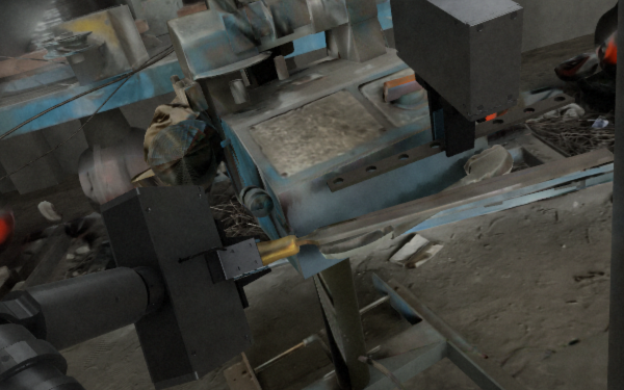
Check: the off-white rectangular slab near 410,258 nearer than 2 meters to camera?
=> Yes
At what distance from the camera does the dark perforated flat bar near 355,176 appear?
=> It's roughly 0.49 meters from the lens.
Please identify which of pixel 203,171 and the yellow handled file near 283,244 is nearest the camera.
=> The yellow handled file near 283,244 is closer to the camera.
What's the camera's distance to pixel 510,297?
=> The camera is 1.42 meters from pixel 510,297.
From where this photo was taken, how far away is pixel 571,380?
=> The camera is 1.13 meters from pixel 571,380.
